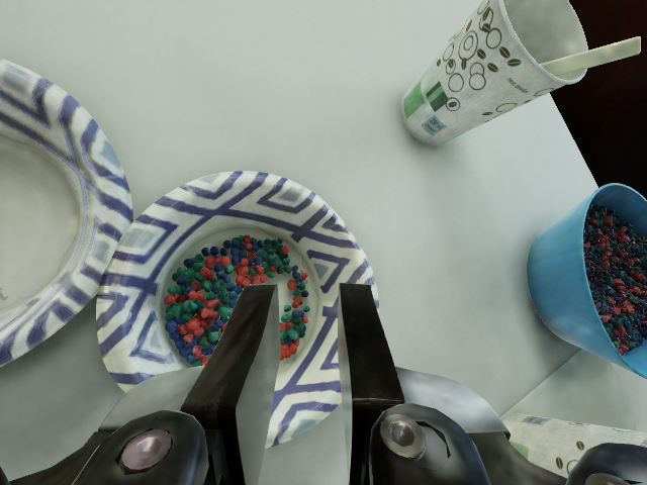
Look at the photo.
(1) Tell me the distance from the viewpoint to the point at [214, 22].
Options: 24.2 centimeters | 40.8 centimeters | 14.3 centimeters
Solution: 24.2 centimeters
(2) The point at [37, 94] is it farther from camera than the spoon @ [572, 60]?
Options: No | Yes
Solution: No
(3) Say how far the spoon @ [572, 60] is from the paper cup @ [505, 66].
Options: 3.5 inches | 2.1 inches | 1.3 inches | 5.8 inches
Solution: 2.1 inches
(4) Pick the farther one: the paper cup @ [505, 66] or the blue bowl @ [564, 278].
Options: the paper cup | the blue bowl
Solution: the blue bowl
